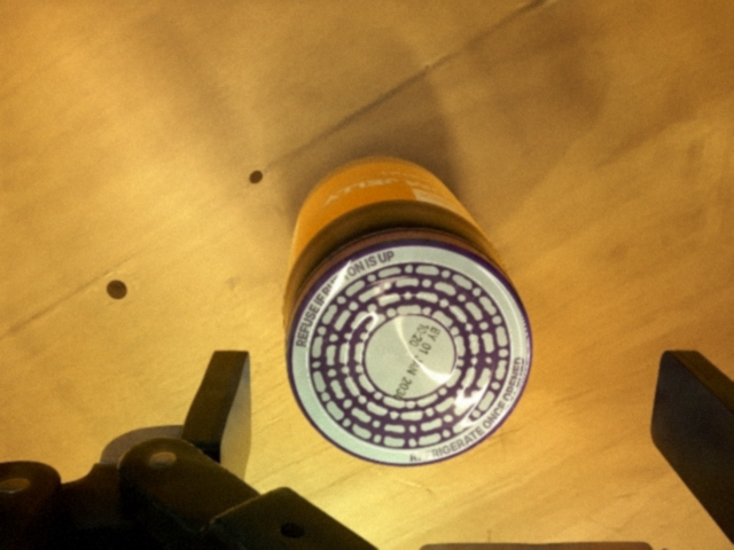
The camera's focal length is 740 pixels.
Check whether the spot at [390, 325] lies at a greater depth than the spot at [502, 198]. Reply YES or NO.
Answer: NO
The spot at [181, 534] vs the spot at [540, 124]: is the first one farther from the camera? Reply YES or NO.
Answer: NO
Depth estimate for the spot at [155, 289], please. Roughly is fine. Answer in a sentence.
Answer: The camera sees the spot at [155, 289] at a depth of 32 cm.
